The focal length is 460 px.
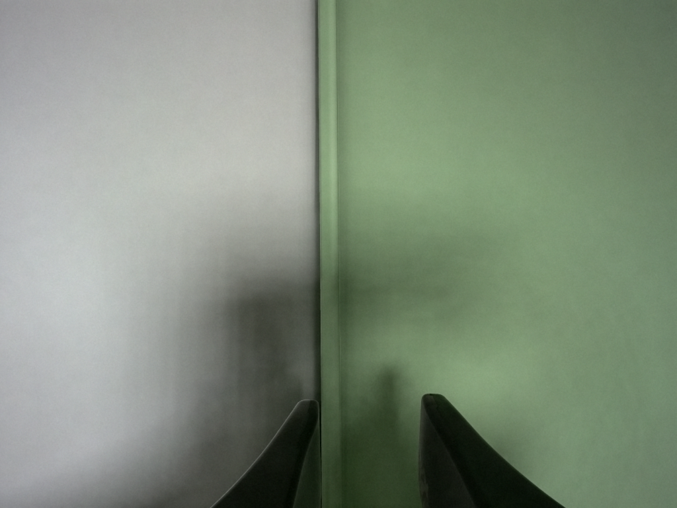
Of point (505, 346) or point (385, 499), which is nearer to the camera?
point (385, 499)

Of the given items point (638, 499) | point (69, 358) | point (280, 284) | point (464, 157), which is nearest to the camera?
point (69, 358)

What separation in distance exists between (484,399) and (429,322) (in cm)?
3.7

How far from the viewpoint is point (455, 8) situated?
0.163 metres

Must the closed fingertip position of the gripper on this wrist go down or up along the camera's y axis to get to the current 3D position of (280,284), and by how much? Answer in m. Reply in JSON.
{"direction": "up", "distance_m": 0.035}

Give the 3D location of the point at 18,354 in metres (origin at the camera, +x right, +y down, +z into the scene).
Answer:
(-0.075, 0.024, 0.109)

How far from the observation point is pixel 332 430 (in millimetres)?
126

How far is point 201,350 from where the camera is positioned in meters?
0.127

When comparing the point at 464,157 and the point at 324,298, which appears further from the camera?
the point at 464,157

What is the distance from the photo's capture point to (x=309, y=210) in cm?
14.1

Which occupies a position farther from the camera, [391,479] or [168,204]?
[391,479]

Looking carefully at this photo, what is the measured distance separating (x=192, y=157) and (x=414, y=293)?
8.1 centimetres

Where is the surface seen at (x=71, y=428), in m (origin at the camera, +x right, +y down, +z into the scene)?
(-0.065, 0.043, 0.113)

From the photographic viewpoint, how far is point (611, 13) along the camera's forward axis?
0.654ft

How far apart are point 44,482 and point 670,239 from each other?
0.254 m

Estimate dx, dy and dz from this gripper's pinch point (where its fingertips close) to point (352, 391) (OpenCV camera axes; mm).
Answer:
(-3, -1, 28)

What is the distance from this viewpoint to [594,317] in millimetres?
191

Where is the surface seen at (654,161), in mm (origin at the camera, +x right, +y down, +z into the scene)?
(143, -42, 210)

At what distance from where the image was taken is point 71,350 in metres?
0.114

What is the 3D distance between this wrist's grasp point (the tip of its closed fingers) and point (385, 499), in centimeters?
4.8

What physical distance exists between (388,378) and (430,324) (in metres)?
0.023

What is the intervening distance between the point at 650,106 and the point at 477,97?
101 mm

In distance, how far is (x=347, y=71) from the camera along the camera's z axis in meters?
0.144

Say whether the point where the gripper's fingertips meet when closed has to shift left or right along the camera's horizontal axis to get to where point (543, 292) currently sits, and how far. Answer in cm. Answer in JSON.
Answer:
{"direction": "right", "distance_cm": 7.2}

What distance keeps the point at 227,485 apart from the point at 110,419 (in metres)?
0.037

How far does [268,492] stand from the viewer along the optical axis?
0.246 feet

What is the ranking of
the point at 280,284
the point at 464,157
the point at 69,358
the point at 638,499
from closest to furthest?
the point at 69,358 < the point at 280,284 < the point at 464,157 < the point at 638,499
